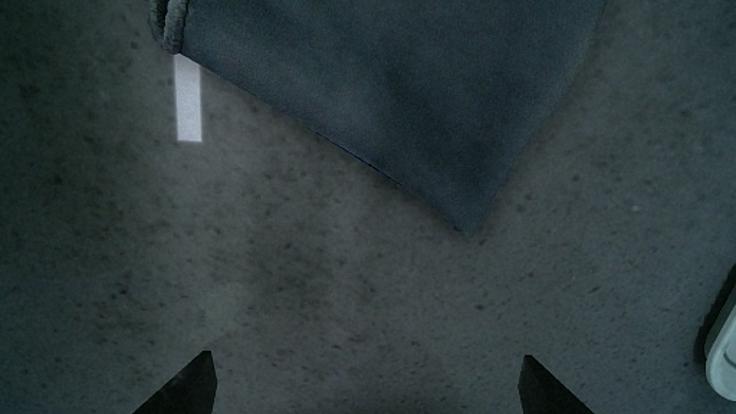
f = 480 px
**Question:** What's the distance from my viewpoint to the surface at (292, 345)? No need to be exact.
**Answer:** 0.23 m

**Question:** Tell me how far into the scene the surface at (559, 263) sits, measured from the camera. No need to be exact.
**Answer:** 0.22 m

**Question:** What's the camera depth reading for the surface at (457, 148)? No need to be exact.
**Answer:** 0.18 m

**Question:** Which is the closer of the two, the surface at (217, 177) or the surface at (259, 339)?
**Answer:** The surface at (217, 177)

